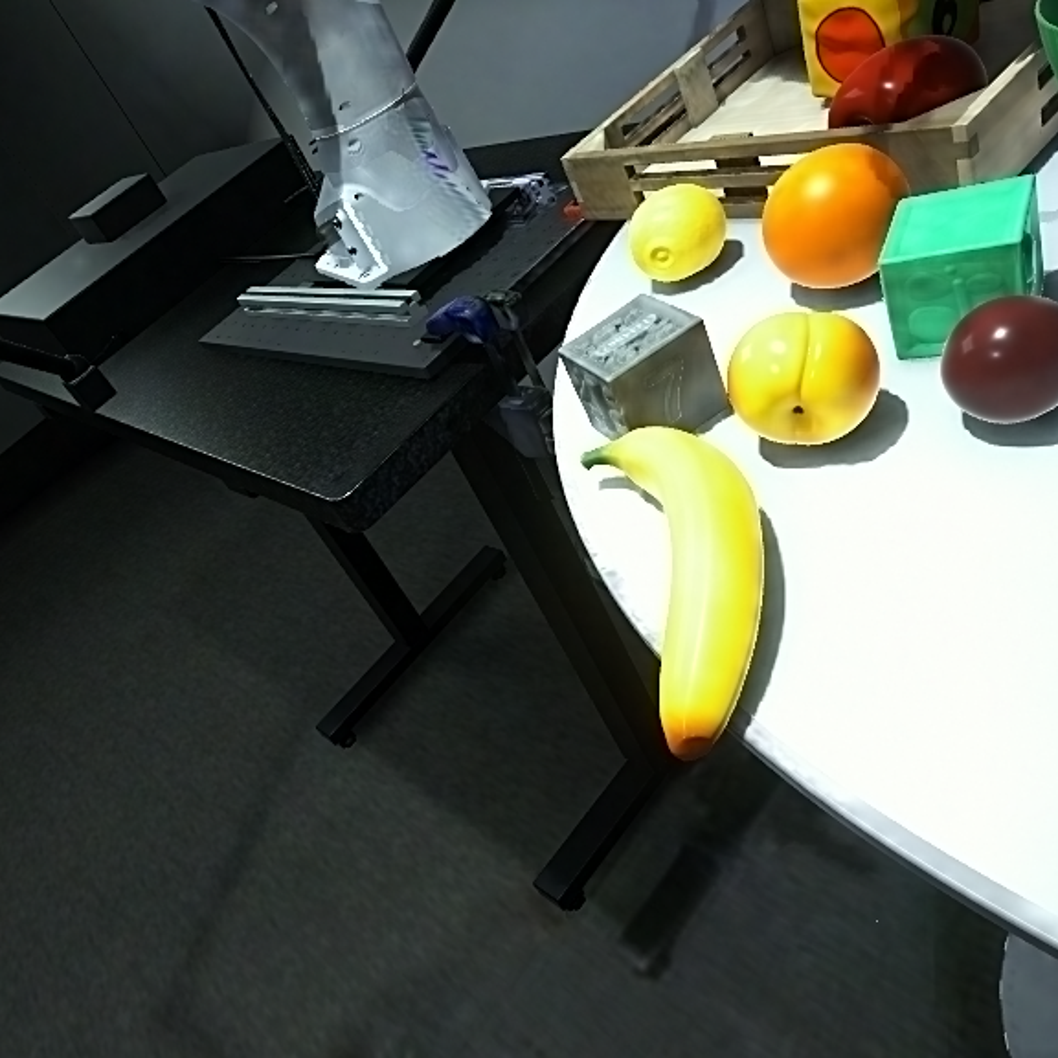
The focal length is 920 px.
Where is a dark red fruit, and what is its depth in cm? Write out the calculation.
Position in the image: (1035, 348)
Opposite edges: (1014, 296), (1014, 422)
Size in the image = 422 - 296 = 126 px
Real size ≈ 4.8 cm
Distance from the camera = focal length * real size / size in the image = 920 * 4.8 / 126 = 35.0 cm
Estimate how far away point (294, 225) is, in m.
1.38
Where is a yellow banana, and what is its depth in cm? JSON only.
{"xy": [702, 682], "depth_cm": 32.5}
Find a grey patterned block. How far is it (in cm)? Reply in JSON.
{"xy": [636, 360], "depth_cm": 43.5}
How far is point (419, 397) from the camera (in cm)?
78.8
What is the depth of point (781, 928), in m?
1.31
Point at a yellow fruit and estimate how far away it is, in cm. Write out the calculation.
Position in the image: (818, 405)
Opposite edges: (803, 312), (803, 444)
Size in the image = 444 - 312 = 132 px
Real size ≈ 5.7 cm
Distance from the camera = focal length * real size / size in the image = 920 * 5.7 / 132 = 39.7 cm
